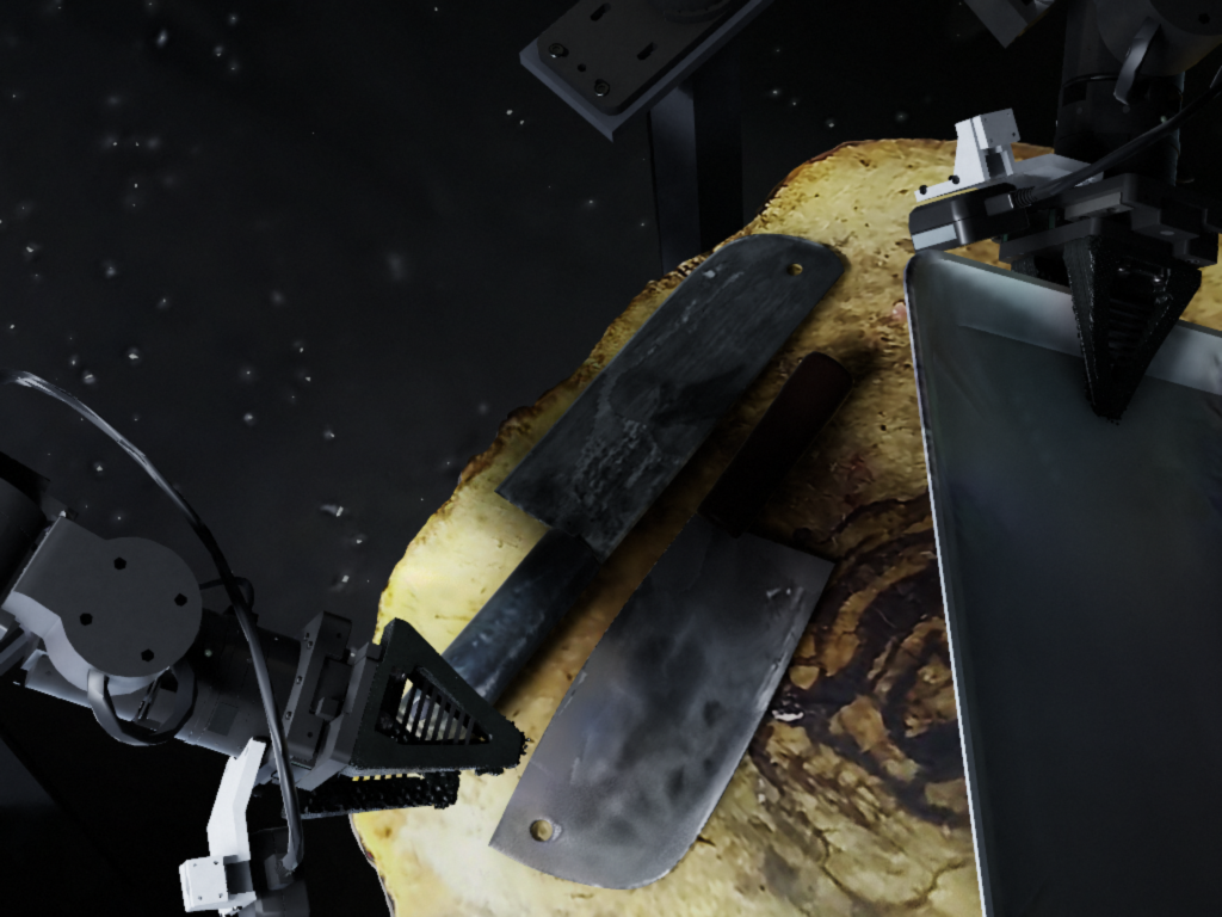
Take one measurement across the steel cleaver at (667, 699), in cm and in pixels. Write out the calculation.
Real size ≈ 31.8 cm
Edge pixels: (569, 880), (848, 370)
Apparent size = √((848 − 569)² + (880 − 370)²) = 581 px
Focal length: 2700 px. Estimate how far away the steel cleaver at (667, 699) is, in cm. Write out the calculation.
Distance from the camera = focal length × real size / apparent size = 2700 × 31.8 / 581 = 147.8 cm
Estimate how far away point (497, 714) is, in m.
1.164
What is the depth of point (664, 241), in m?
1.936
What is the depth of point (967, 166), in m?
1.209
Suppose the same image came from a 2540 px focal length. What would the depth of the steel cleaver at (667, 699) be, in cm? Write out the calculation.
Distance from the camera = focal length × real size / apparent size = 2540 × 31.8 / 581 = 139.0 cm
